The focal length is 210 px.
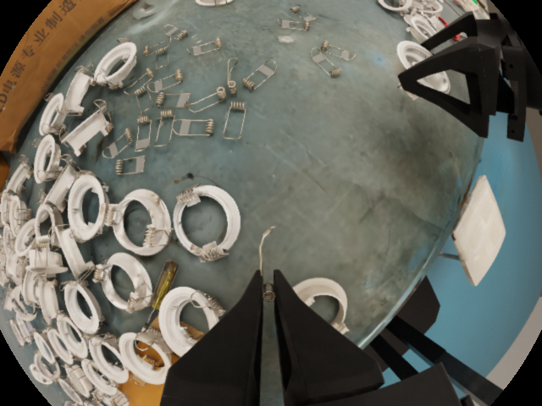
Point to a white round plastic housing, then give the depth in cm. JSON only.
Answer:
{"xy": [306, 288], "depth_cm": 16.2}

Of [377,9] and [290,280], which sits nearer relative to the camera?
[290,280]

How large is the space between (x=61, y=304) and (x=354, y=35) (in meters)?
0.535

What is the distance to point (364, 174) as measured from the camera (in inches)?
6.90

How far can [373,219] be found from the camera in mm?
173

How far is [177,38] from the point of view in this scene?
0.176m

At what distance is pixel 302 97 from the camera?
17.8 cm

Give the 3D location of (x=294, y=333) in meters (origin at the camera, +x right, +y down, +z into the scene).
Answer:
(0.007, 0.038, 0.051)

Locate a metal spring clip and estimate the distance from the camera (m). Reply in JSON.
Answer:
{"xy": [269, 294], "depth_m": 0.105}

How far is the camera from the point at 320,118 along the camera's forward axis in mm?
177

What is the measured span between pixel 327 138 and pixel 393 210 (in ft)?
0.307

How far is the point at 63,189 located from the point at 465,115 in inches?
13.69

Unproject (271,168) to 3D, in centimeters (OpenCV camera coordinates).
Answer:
(0.0, -2.9, 17.2)

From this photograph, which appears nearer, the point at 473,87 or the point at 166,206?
the point at 473,87

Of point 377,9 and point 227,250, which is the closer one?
point 227,250

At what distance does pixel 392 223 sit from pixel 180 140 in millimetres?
214

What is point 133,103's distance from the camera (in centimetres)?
17.2

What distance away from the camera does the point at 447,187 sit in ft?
0.587

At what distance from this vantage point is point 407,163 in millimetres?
178
